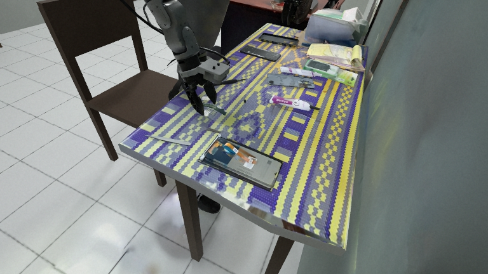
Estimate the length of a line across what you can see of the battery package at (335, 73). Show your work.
Real size ≈ 19.1 cm
Edge pixels: (305, 63), (355, 80)
Apparent size = √((355 − 305)² + (80 − 63)²) = 53 px
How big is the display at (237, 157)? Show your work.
Real size ≈ 16.4 cm
Edge pixels: (212, 147), (277, 175)
Apparent size = √((277 − 212)² + (175 − 147)²) = 71 px
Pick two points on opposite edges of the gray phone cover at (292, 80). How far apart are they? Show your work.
Real size ≈ 16.3 cm
Edge pixels: (266, 78), (313, 83)
Apparent size = √((313 − 266)² + (83 − 78)²) = 47 px
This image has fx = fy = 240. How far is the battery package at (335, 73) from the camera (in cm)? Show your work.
Distance = focal length × real size ÷ apparent size = 240 × 19.1 ÷ 53 = 86.5 cm
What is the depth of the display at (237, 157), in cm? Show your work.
Distance = focal length × real size ÷ apparent size = 240 × 16.4 ÷ 71 = 55.4 cm
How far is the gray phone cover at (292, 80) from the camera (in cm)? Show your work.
Distance = focal length × real size ÷ apparent size = 240 × 16.3 ÷ 47 = 83.2 cm
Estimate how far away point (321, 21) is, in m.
0.977
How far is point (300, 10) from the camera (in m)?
1.238
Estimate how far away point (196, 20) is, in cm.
72.4
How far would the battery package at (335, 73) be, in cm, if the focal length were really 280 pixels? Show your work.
Distance = focal length × real size ÷ apparent size = 280 × 19.1 ÷ 53 = 100.9 cm
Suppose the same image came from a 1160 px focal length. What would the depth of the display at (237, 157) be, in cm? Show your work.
Distance = focal length × real size ÷ apparent size = 1160 × 16.4 ÷ 71 = 267.9 cm
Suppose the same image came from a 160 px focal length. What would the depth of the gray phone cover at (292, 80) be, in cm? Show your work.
Distance = focal length × real size ÷ apparent size = 160 × 16.3 ÷ 47 = 55.5 cm
